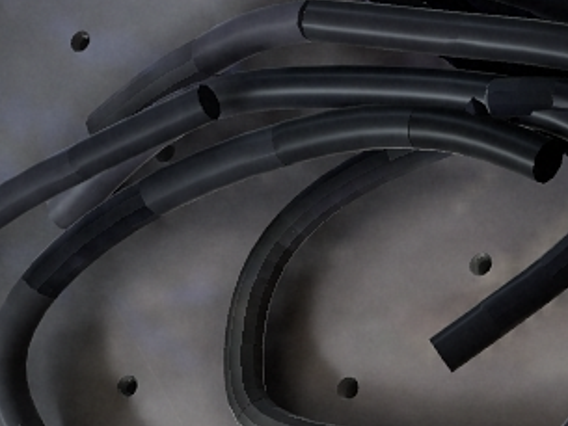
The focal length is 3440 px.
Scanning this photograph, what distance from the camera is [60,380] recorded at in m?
0.80

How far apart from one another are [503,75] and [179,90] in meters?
0.09

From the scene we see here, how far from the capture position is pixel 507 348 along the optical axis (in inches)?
29.25

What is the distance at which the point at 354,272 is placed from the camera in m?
0.77

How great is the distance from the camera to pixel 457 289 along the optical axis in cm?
75.3

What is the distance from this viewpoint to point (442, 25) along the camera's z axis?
28.98 inches

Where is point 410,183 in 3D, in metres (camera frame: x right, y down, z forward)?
(0.028, -0.007, 0.767)

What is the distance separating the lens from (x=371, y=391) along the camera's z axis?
75.6 centimetres

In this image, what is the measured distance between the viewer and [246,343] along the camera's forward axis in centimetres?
76.3

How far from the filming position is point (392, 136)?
2.425 feet

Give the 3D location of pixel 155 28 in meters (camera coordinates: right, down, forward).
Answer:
(-0.030, -0.044, 0.813)

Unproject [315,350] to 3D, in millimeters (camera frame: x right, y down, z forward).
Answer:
(7, 31, 766)

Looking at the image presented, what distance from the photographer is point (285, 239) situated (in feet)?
2.50
